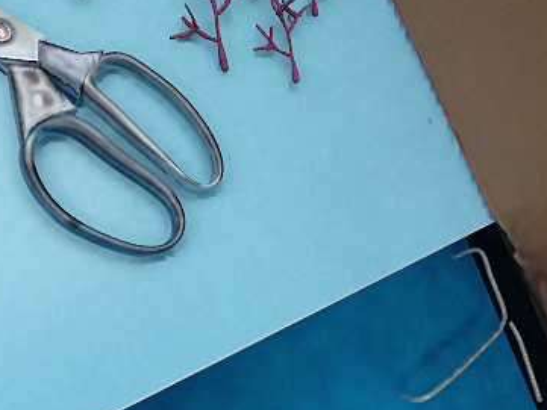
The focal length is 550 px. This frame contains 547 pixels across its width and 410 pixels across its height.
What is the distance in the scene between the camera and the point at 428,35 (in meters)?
0.412

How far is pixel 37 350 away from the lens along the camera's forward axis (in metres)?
0.226

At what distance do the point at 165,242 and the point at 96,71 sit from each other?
0.091 metres

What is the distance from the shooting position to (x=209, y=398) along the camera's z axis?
1.033m

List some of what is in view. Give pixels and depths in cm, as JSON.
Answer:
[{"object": "twig", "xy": [279, 8], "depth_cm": 34.3}]

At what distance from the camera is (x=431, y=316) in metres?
1.413

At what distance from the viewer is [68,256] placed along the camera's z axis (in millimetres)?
245

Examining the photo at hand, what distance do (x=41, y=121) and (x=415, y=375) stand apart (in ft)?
4.106

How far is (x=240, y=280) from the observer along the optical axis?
0.289 m

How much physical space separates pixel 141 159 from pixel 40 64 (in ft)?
0.213

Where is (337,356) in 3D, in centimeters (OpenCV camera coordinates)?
(13.9, 33.4, 122.1)

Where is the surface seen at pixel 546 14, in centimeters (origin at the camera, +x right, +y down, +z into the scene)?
(16.7, -11.7, 34.9)

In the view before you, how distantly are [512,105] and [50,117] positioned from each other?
0.294 metres

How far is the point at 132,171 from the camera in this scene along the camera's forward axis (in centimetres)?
26.3

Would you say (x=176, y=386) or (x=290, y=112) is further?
(x=176, y=386)

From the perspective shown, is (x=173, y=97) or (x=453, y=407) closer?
(x=173, y=97)

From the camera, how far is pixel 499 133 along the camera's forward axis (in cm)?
39.1

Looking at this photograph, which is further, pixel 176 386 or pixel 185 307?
pixel 176 386
